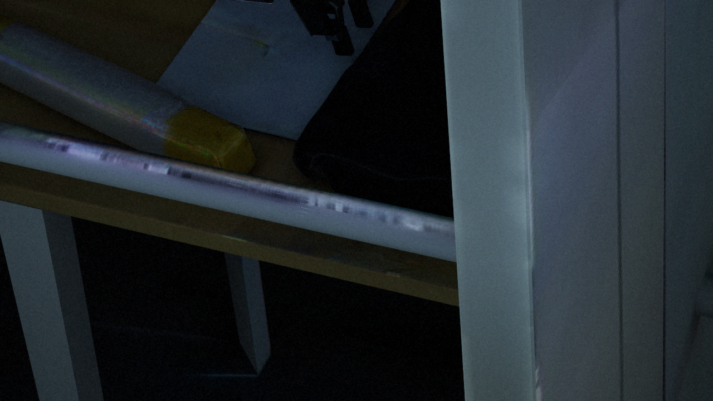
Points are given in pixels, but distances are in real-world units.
So how far is the point at (52, 256) from the point at (379, 260)? No need to be exact.
About 0.4m apart.
How far is the point at (102, 18) from where the picture was taken? No need to be exact.
Estimated at 3.3m.
how far away is the point at (168, 155) from the camera in this shot
No need to be exact.
Close to 3.1m.
How far off is the point at (52, 256) from whoever took this picture? No need to be exact.
Its depth is about 3.2m.
Which object lies further away from the lens, the point at (303, 290) or the point at (75, 306)?
I'd go with the point at (303, 290).
What's the distance between the point at (75, 306) and the point at (102, 18)? No need to be exact.
Somewhere around 0.3m.
Kindly provide the distance between the point at (303, 290) and the point at (314, 124). No need to be exact.
Around 0.9m.
